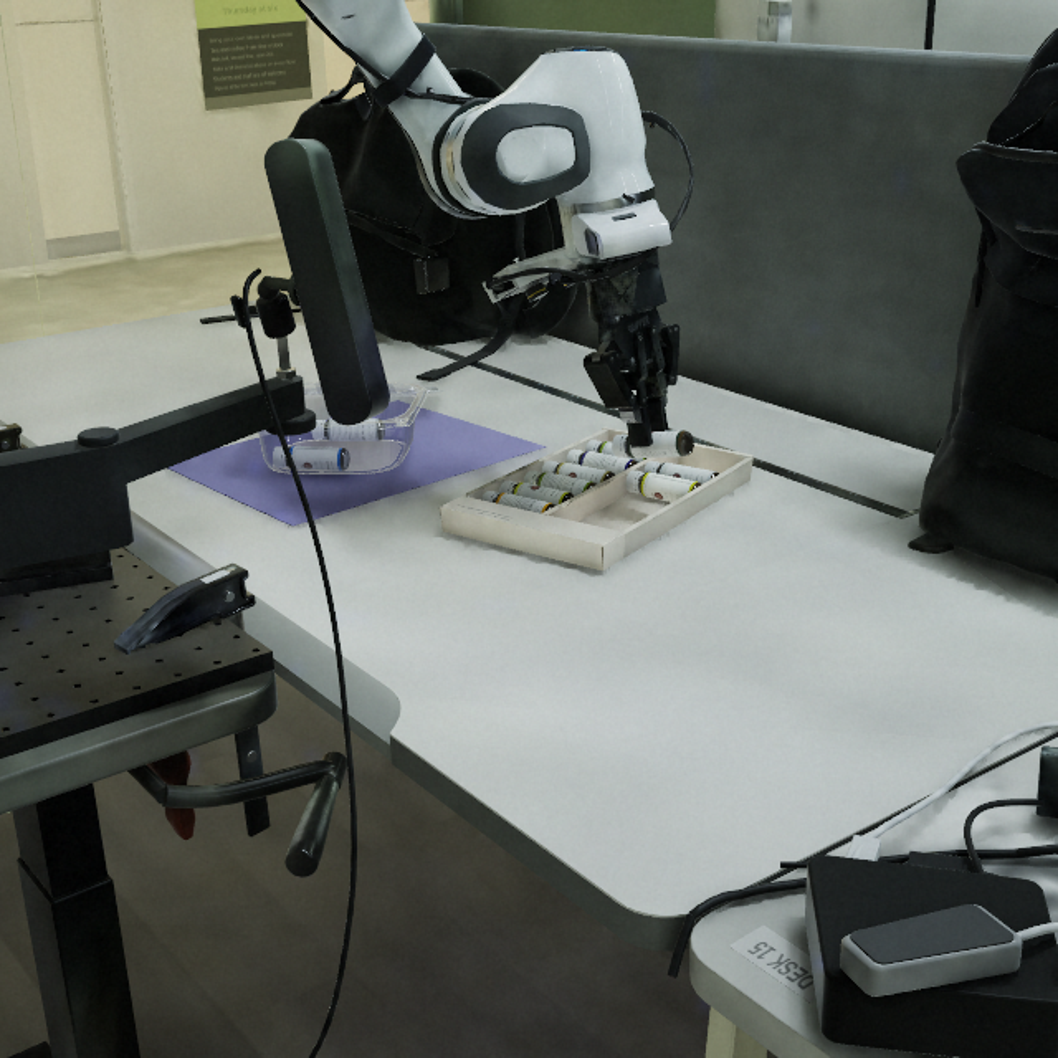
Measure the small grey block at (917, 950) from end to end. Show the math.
Actual span ~ 8.8 cm
Edge pixels: (840, 965), (1016, 933)
Span in pixels = sqrt((1016 - 840)**2 + (965 - 933)**2) = 179 px
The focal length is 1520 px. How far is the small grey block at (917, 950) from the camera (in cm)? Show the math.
Depth = focal length * actual span / span in pixels = 1520 * 8.8 / 179 = 74.7 cm
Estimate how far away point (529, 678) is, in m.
1.15
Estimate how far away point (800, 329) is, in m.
1.74
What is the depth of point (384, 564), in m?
1.36
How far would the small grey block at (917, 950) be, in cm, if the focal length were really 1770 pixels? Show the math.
Depth = focal length * actual span / span in pixels = 1770 * 8.8 / 179 = 87.0 cm
